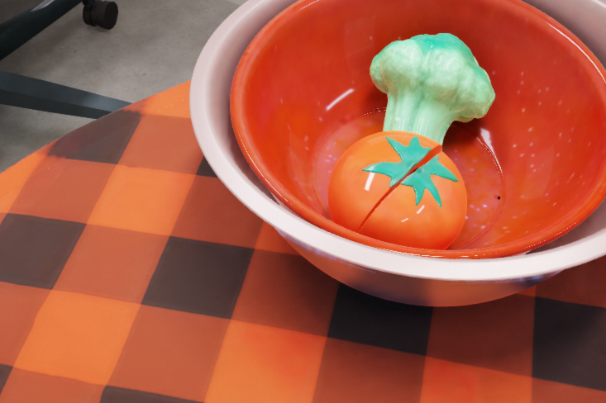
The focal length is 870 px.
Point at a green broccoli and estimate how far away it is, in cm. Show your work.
Pixel: (441, 95)
Opposite edges: (421, 34), (444, 136)
Apparent size = √((444 − 421)² + (136 − 34)²) = 105 px
Real size ≈ 4.8 cm
Distance = focal length × real size ÷ apparent size = 870 × 4.8 ÷ 105 = 39.8 cm
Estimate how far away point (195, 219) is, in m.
0.41
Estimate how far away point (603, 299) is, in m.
0.36
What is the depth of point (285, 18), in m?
0.40
